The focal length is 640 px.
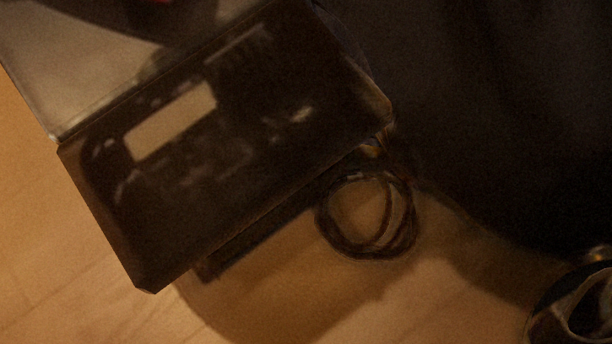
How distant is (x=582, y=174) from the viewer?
0.439 m

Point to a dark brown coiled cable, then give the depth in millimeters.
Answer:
(357, 251), 530 millimeters

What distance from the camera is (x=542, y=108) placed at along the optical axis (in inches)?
14.81

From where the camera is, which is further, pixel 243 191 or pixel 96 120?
pixel 96 120

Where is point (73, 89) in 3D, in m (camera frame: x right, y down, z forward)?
(-0.119, -0.042, 0.341)

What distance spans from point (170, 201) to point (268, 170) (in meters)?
0.049

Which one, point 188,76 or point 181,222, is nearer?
point 181,222

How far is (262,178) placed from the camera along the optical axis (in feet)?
0.995

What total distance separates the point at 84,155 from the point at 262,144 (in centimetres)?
9.0

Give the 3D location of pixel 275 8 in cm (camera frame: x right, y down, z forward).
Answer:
(-1.6, -8.5, 33.9)

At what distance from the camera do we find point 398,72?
374mm

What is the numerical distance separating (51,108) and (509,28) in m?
0.242

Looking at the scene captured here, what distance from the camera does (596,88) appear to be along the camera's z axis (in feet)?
1.171

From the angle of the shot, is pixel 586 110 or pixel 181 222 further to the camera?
pixel 586 110

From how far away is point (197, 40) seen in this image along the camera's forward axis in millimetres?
341

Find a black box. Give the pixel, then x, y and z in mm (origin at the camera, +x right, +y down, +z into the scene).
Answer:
[165,196], at (-66, 12, 309)

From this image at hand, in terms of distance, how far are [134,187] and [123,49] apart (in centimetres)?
7.9

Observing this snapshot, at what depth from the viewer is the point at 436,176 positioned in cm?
44.0

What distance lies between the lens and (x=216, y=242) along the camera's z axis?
0.305m
